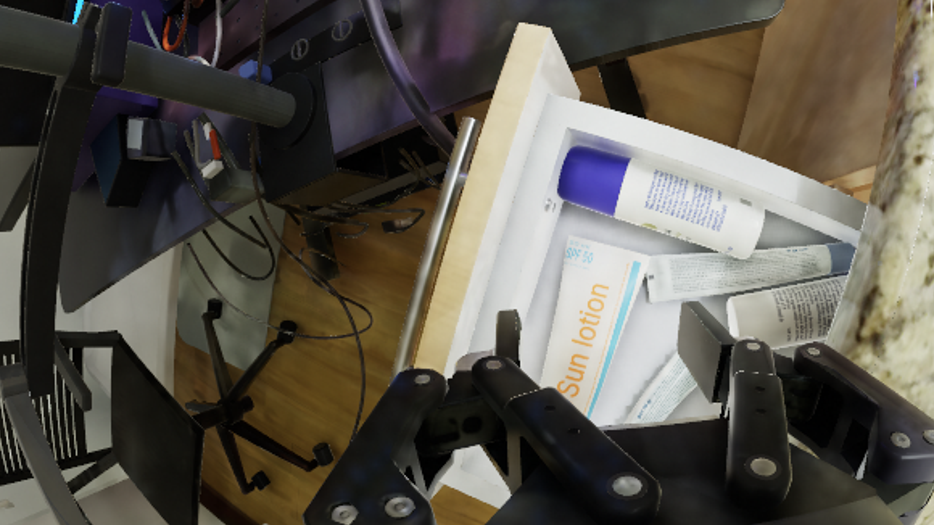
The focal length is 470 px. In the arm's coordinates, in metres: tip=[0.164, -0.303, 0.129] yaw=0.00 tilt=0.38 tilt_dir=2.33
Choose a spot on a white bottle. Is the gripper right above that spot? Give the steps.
White bottle: pixel (696, 219)
Spot straight below the gripper: (616, 292)
Error right in the image ≈ 0.048 m
Error up in the image ≈ 0.042 m
Image right, in the arm's axes = (cos(yaw), sin(yaw)) = (cos(0.00), sin(0.00)) = (1.000, 0.000)
Image up, in the arm's axes = (-sin(yaw), cos(yaw)) = (0.000, 1.000)
Move = error right × image right + error up × image up = 0.048 × (1.000, 0.000) + 0.042 × (0.000, 1.000) = (0.048, 0.042) m
Target = tip + move = (0.164, -0.303) + (0.048, 0.042) = (0.212, -0.261) m
Length of the move = √(0.048² + 0.042²) = 0.064 m
Lined up (within 0.02 m)? 0.064 ≥ 0.02, so no
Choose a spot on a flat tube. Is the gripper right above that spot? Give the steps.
Flat tube: pixel (719, 271)
Spot straight below the gripper: (616, 292)
Error right in the image ≈ 0.065 m
Error up in the image ≈ 0.011 m
Image right, in the arm's axes = (cos(yaw), sin(yaw)) = (cos(0.00), sin(0.00)) = (1.000, 0.000)
Image up, in the arm's axes = (-sin(yaw), cos(yaw)) = (0.000, 1.000)
Move = error right × image right + error up × image up = 0.065 × (1.000, 0.000) + 0.011 × (0.000, 1.000) = (0.065, 0.011) m
Target = tip + move = (0.164, -0.303) + (0.065, 0.011) = (0.229, -0.292) m
Length of the move = √(0.065² + 0.011²) = 0.066 m
Lined up (within 0.02 m)? 0.066 ≥ 0.02, so no
